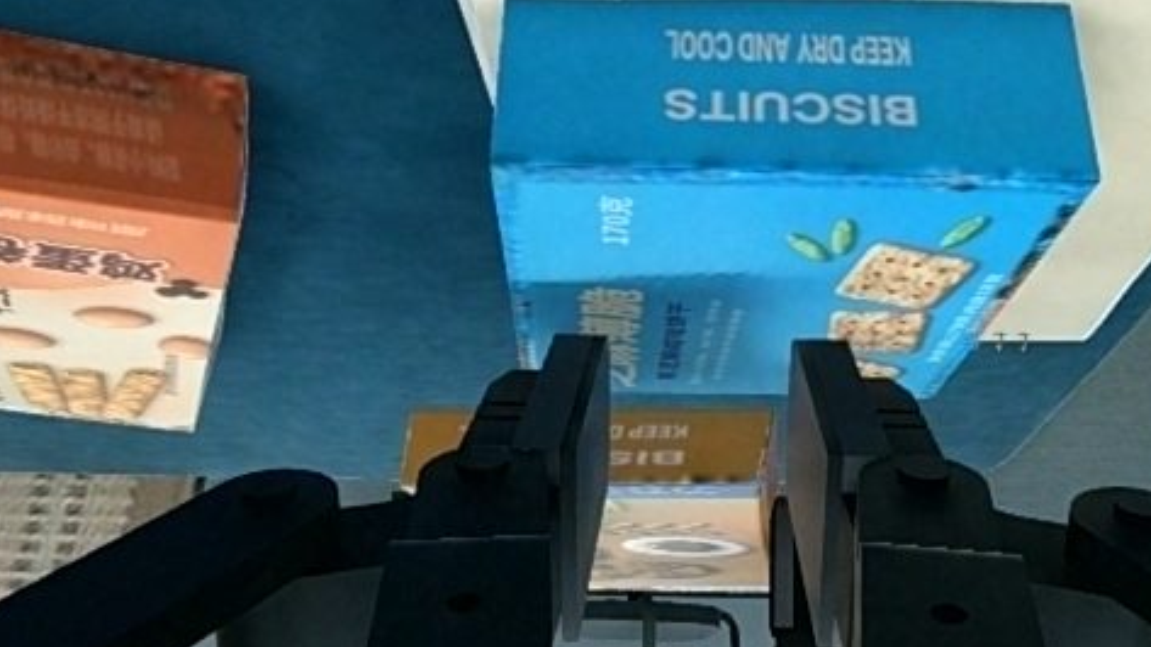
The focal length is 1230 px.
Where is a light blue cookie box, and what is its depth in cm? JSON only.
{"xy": [940, 203], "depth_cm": 28.3}
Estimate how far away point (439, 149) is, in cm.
37.5
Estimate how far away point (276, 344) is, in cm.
54.2
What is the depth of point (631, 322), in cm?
35.5
